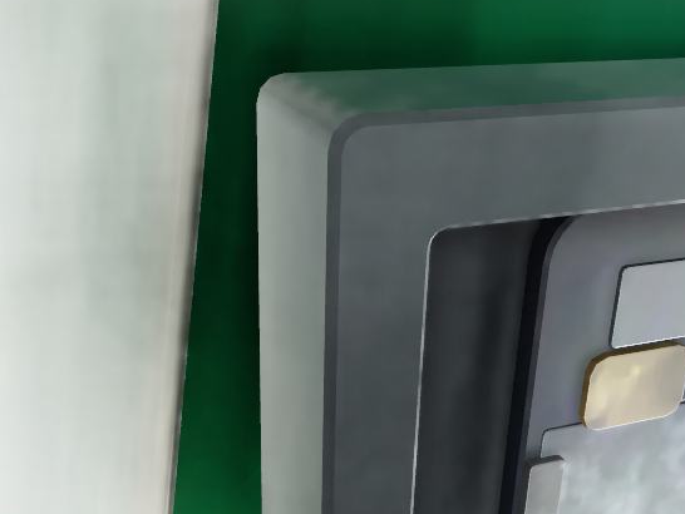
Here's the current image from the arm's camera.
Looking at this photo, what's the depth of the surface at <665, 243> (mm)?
133mm from the camera.
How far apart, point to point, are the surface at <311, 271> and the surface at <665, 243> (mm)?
About 61mm apart.
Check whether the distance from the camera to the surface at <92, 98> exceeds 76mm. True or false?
true
